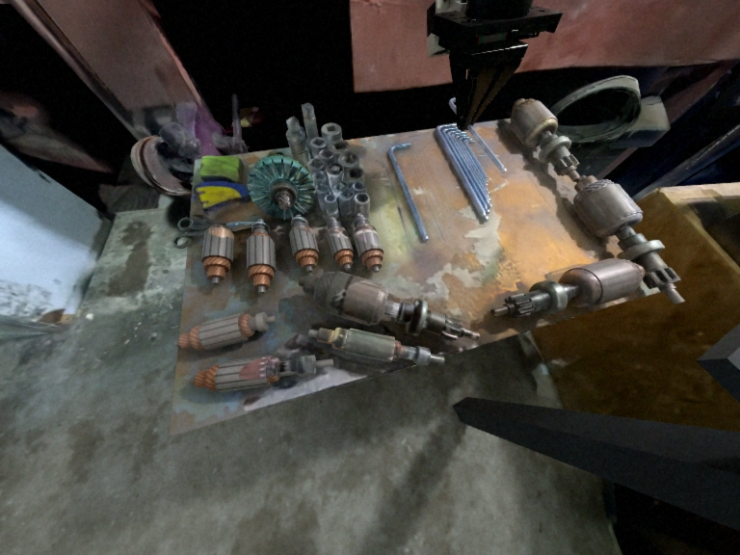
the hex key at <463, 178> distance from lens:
36 cm
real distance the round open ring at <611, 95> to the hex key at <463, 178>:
57 cm
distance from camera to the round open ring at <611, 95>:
56 cm
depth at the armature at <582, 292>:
26 cm
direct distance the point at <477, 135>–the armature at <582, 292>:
22 cm
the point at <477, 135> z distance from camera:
27 cm
